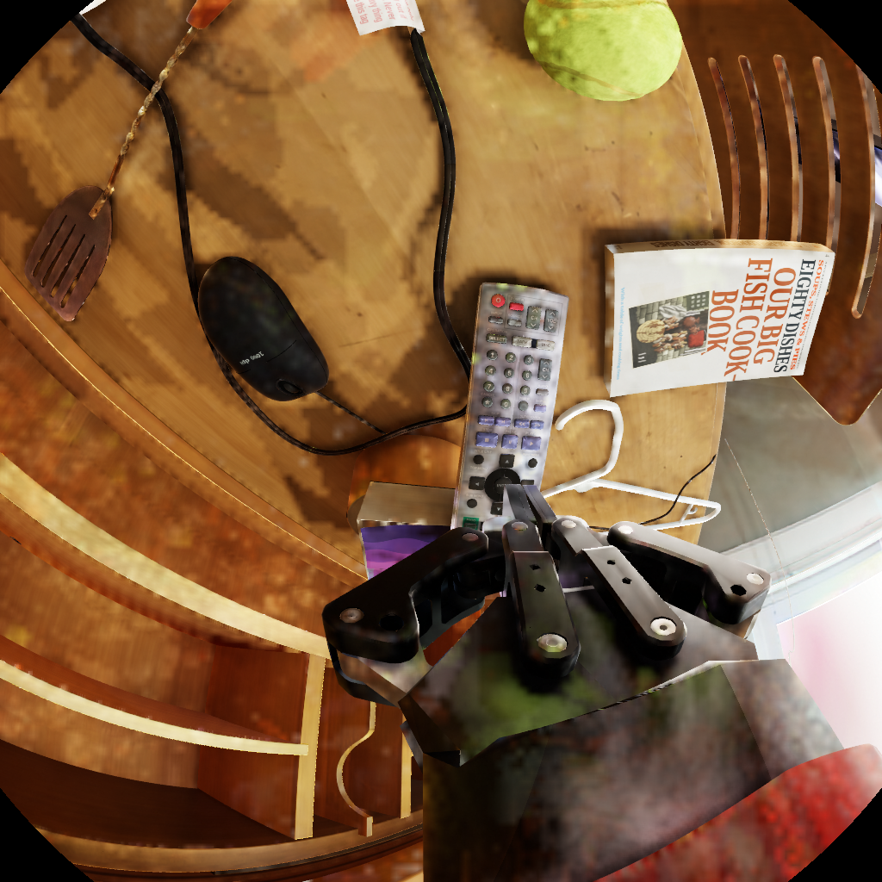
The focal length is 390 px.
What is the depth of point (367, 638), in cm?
7.5
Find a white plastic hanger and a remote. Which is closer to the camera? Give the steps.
White plastic hanger: pixel (592, 482), depth ~ 34.4 cm
Remote: pixel (532, 335), depth ~ 20.3 cm
Comparison: 20.3 < 34.4
Closer to the camera: remote
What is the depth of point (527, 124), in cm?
13.6
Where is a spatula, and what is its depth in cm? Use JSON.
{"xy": [78, 209], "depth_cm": 13.3}
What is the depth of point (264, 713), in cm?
23.5
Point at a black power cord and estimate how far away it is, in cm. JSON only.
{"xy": [405, 12], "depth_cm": 8.4}
